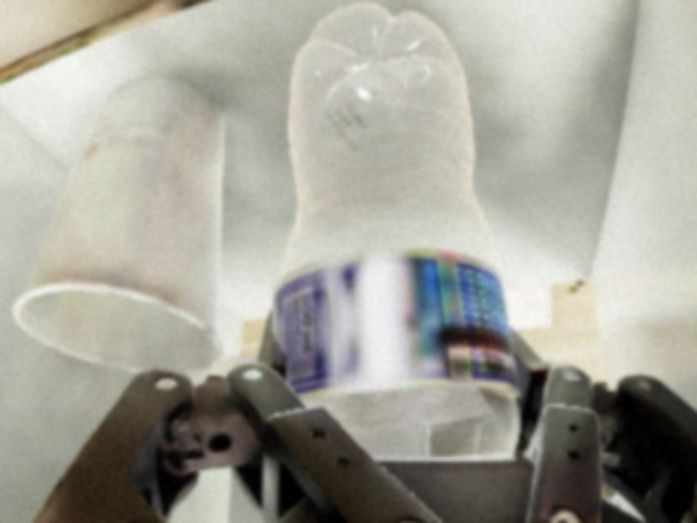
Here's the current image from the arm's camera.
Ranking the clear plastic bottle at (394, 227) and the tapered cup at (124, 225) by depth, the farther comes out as the tapered cup.
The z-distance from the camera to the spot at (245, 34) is 20.5 cm.
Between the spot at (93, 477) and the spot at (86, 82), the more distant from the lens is the spot at (86, 82).
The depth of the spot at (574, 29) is 20.1 cm.
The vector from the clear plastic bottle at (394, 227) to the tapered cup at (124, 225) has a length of 9.6 cm.
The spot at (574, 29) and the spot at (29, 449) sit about 30.1 cm from each other.
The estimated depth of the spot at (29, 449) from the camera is 22.0 cm.
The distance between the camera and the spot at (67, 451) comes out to 24.4 cm.
